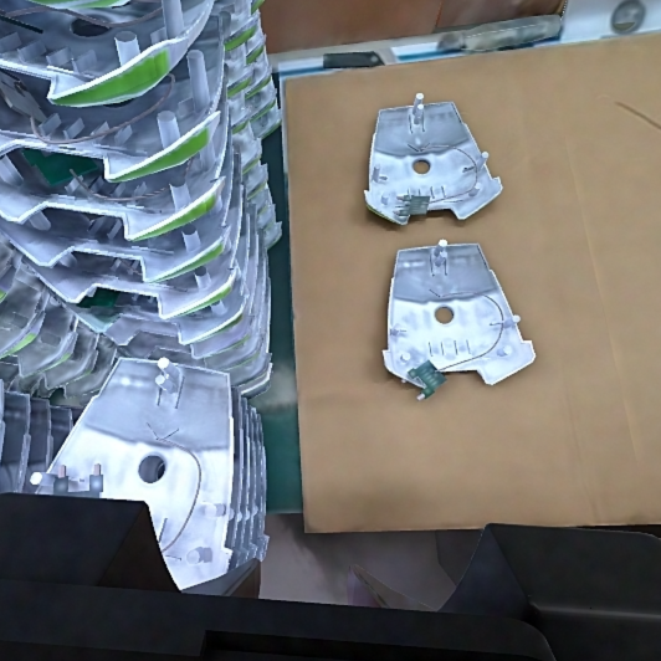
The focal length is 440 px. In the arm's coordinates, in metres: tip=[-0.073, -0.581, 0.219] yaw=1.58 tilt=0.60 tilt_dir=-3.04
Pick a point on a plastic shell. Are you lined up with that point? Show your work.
Plastic shell: at (434, 287)
Spot straight below the gripper: (321, 493)
Error right in the image ≈ 0.083 m
Error up in the image ≈ 0.159 m
Image right, in the arm's axes = (cos(yaw), sin(yaw)) = (cos(1.58), sin(1.58)) = (-0.009, 1.000)
Image up, in the arm's axes = (-sin(yaw), cos(yaw)) = (-1.000, -0.009)
Move = error right × image right + error up × image up = 0.083 × (-0.009, 1.000) + 0.159 × (-1.000, -0.009) = (-0.160, 0.082) m
Target = tip + move = (-0.073, -0.581) + (-0.160, 0.082) = (-0.233, -0.499) m
Length of the move = √((-0.160)² + 0.082²) = 0.180 m
Lined up (within 0.02 m)? 0.180 ≥ 0.02, so no
